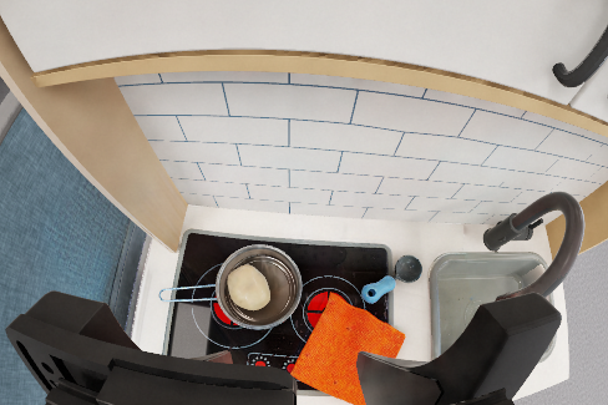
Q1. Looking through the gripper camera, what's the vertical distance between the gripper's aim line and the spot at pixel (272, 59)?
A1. up: 5.9 in

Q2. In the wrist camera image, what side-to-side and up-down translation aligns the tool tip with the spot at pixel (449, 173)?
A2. right: 6.4 in, up: 2.5 in

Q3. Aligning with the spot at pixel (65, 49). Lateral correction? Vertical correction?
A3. left: 4.3 in, up: 6.5 in

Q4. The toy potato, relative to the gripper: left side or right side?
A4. left

